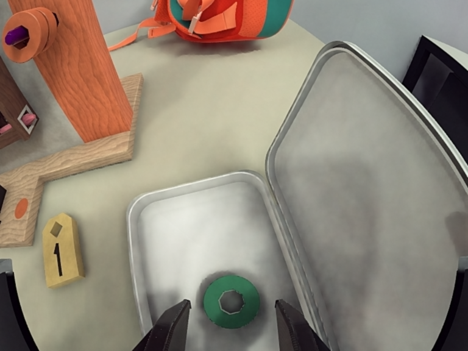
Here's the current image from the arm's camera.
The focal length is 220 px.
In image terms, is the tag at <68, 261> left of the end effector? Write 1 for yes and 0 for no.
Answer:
1
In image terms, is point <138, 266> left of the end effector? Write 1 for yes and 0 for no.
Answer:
1
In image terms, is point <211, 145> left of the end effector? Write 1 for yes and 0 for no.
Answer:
1
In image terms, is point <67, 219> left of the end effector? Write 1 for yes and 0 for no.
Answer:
1
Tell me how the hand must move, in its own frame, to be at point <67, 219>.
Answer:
left by 13.0 cm, up by 2.3 cm, forward by 4.5 cm
